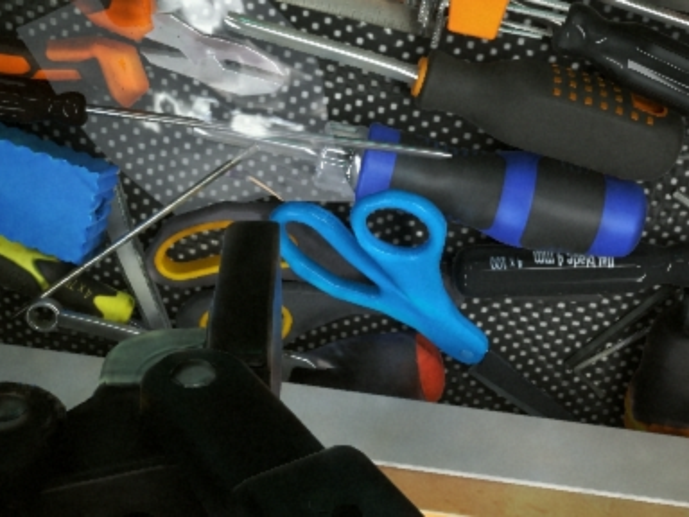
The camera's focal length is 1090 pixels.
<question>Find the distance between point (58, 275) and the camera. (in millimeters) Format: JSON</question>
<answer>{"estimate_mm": 466}</answer>
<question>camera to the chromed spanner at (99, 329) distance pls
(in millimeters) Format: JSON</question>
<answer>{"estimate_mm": 467}</answer>
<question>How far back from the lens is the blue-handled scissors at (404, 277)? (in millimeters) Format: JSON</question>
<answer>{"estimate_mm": 451}</answer>
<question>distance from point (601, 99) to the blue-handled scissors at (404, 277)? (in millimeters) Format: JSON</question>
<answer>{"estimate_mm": 106}</answer>
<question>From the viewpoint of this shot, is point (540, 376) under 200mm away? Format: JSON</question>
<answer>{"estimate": false}</answer>
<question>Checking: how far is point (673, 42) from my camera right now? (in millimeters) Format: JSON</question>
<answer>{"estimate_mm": 407}</answer>
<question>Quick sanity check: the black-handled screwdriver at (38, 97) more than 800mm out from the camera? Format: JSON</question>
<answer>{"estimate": false}</answer>
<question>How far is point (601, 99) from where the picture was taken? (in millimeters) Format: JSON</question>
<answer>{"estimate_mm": 409}</answer>
